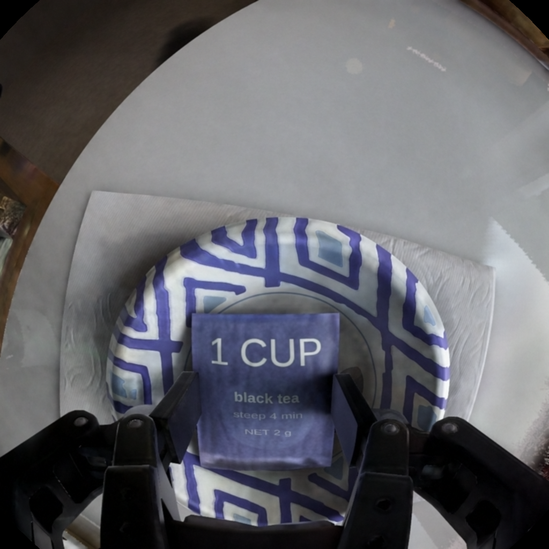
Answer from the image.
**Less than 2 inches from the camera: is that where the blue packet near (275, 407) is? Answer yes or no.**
No.

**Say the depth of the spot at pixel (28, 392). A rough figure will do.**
~5 inches.

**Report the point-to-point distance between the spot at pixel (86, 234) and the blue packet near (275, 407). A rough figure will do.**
~6 inches.

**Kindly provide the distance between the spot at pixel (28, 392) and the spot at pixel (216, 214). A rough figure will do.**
~9 inches.

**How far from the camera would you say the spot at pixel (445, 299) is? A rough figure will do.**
~5 inches.

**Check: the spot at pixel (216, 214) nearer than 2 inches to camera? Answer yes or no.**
No.

